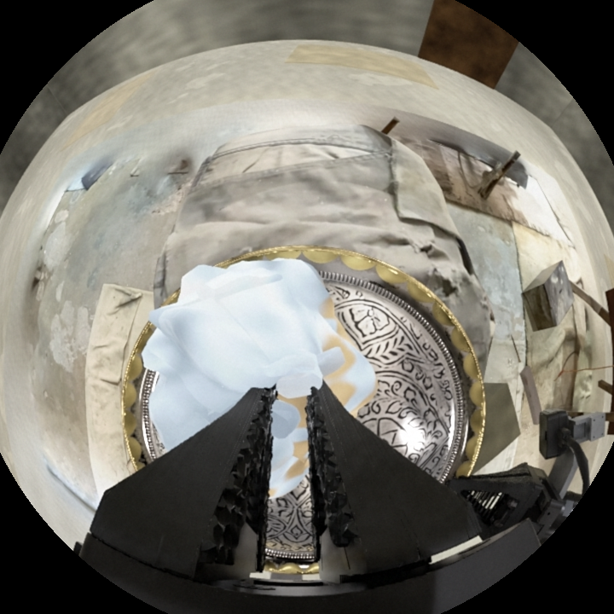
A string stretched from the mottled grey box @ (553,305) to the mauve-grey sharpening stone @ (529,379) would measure 21.9 cm.
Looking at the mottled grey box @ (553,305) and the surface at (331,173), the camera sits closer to the surface at (331,173).
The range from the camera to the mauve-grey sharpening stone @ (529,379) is 43.1 cm.
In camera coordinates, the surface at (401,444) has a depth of 15.9 cm.
